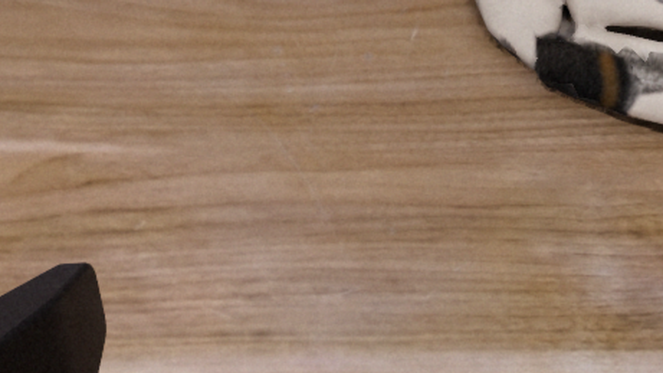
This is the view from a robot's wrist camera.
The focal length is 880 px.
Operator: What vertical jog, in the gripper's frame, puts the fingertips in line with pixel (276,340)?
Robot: down 6.2 inches
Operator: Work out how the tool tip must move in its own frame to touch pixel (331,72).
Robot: left 0.6 inches, down 2.7 inches and forward 12.8 inches
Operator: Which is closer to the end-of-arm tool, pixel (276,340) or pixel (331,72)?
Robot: pixel (276,340)
